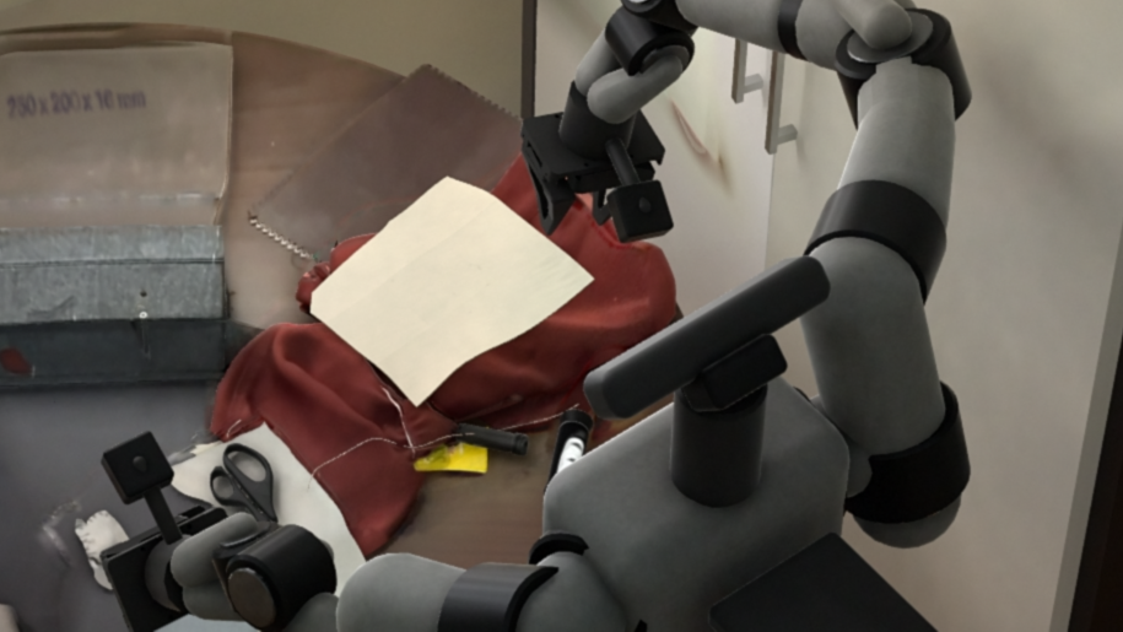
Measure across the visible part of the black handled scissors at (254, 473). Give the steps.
Real size ≈ 4.7 cm
Endpoints: (240, 506), (263, 455)
Size in the image = √((263 - 240)² + (506 - 455)²) = 56 px
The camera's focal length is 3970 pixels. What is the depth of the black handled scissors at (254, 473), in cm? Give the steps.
Distance from the camera = focal length × real size / size in the image = 3970 × 4.7 / 56 = 333.2 cm
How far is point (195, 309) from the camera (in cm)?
326.5
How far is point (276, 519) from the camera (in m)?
3.170
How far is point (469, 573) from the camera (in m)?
2.600
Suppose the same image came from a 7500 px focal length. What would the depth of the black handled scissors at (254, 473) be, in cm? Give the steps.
Distance from the camera = focal length × real size / size in the image = 7500 × 4.7 / 56 = 629.5 cm
